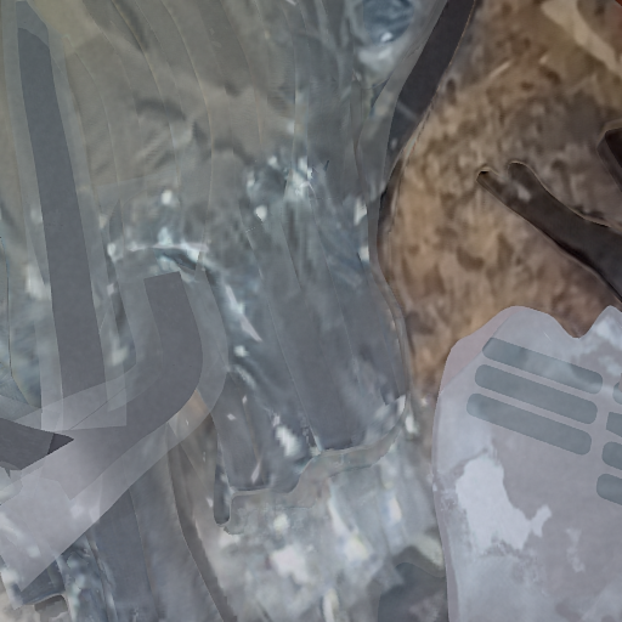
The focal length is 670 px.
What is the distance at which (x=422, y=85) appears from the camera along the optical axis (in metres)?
0.620

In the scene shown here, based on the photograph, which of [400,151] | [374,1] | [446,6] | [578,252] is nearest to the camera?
[578,252]

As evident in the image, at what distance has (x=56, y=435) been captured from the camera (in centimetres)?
39.8

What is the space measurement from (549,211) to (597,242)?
0.046 m

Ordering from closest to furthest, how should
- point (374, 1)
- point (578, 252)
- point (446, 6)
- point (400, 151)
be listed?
point (578, 252) → point (400, 151) → point (374, 1) → point (446, 6)

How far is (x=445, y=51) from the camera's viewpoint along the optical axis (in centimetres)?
64.5

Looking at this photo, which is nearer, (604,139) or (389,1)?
(604,139)

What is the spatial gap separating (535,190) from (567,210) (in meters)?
0.033

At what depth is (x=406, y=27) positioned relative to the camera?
0.631m

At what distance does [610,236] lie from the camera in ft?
1.771

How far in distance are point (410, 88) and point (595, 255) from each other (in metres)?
0.226

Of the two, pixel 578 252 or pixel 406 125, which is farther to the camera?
pixel 406 125

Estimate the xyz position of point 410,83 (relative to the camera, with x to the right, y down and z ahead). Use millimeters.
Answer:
(92, -211, 619)

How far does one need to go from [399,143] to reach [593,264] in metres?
0.188

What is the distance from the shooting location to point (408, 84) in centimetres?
61.7

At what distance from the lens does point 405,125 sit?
58.9cm

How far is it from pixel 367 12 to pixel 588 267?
12.14 inches

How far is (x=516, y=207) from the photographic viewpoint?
1.845ft

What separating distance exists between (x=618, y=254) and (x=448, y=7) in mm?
314

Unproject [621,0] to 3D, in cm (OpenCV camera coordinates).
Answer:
(36.3, -36.3, 78.2)

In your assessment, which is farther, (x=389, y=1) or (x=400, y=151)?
(x=389, y=1)

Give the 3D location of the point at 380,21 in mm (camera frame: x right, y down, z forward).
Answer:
(65, -270, 624)

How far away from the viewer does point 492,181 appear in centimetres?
57.1
